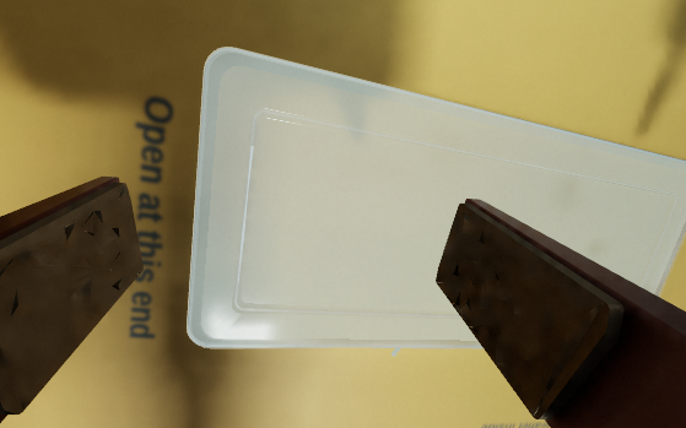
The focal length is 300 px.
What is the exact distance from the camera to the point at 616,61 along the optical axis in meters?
0.18

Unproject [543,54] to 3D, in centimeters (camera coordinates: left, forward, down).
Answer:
(-9.2, 16.6, -7.3)

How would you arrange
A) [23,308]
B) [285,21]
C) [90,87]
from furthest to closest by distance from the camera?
1. [285,21]
2. [90,87]
3. [23,308]

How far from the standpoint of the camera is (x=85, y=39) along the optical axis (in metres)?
0.10

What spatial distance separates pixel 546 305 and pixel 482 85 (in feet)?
0.44

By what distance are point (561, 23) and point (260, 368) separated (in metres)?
0.22

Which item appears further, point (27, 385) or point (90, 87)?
point (90, 87)

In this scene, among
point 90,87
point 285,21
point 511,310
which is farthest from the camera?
point 285,21

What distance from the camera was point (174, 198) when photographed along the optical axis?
0.12 m

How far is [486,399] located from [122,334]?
0.698 ft

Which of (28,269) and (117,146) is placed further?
(117,146)

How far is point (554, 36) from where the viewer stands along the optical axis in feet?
0.55

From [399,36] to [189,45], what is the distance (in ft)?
0.28

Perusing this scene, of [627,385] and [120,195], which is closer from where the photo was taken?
[627,385]

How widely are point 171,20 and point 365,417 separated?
20.8cm

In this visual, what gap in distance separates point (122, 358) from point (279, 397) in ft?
0.25

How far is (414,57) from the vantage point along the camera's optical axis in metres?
0.14

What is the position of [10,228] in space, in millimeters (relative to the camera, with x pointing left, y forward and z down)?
(46, 36, 2)

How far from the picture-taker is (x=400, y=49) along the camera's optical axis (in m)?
0.14

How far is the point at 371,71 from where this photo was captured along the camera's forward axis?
0.453 feet

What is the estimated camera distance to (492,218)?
0.07 m

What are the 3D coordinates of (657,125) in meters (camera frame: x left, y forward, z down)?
(-0.173, 0.200, -0.046)

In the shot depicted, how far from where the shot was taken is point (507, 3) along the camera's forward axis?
0.510 ft
